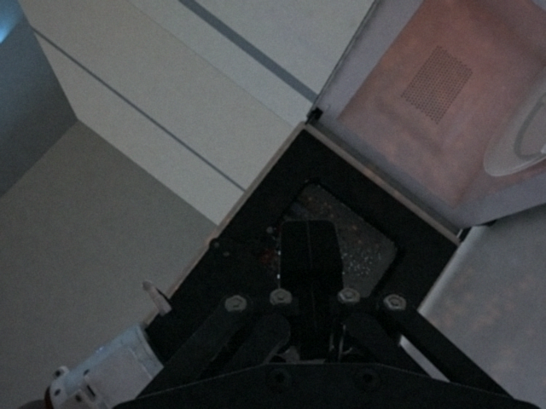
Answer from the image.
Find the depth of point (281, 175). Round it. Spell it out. Fifty-eight centimetres
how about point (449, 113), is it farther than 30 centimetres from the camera Yep
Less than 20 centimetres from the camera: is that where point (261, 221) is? Nope
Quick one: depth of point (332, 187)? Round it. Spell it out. Fifty-eight centimetres
